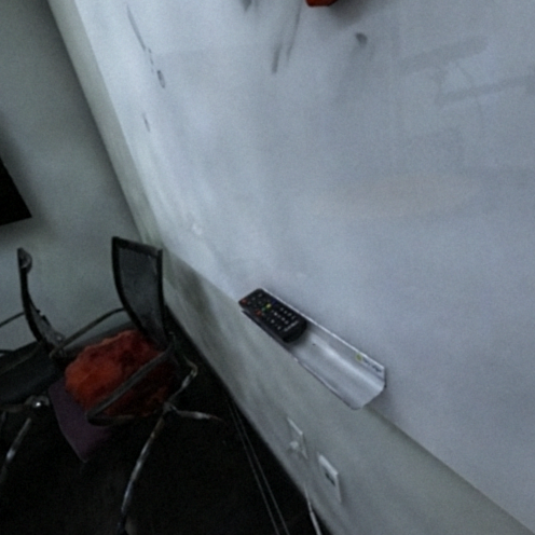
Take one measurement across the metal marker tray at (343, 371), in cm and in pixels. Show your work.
Real size ≈ 6.3 cm
Edge pixels: (299, 363), (327, 331)
Size in pixels = √((327 − 299)² + (363 − 331)²) = 43 px
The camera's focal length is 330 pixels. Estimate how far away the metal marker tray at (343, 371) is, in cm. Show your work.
Depth = focal length × real size ÷ size in pixels = 330 × 6.3 ÷ 43 = 48.3 cm
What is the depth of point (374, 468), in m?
0.60
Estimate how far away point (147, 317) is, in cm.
129.7
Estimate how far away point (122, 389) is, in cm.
100.6
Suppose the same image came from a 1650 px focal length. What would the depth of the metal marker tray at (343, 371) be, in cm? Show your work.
Depth = focal length × real size ÷ size in pixels = 1650 × 6.3 ÷ 43 = 241.7 cm
